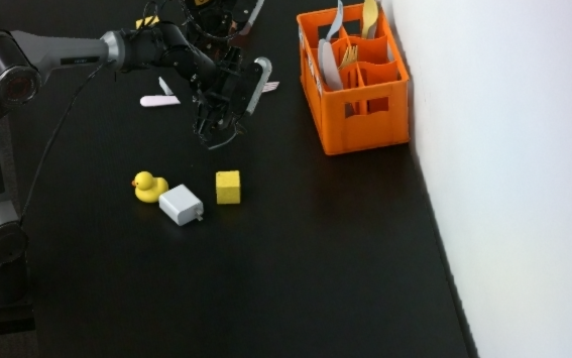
1. From where this photo was taken, how far away is the pale pinkish-grey knife @ (x=332, y=84)?
It's about 14.8ft away.
2. The white charger plug @ (x=192, y=209) and the yellow cube @ (x=232, y=190): distance?
Looks like 0.2ft.
3. How far away does the white charger plug @ (x=192, y=209) sit from the point where this was shot?
Close to 14.5ft.
